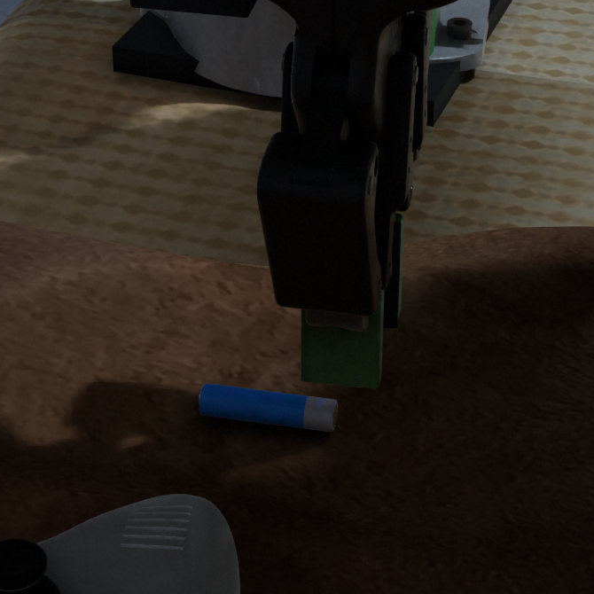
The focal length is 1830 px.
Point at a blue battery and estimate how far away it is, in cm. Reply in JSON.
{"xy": [274, 410], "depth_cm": 57.7}
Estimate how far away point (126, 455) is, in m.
0.568
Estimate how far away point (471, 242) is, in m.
0.702
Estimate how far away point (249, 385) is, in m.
0.602
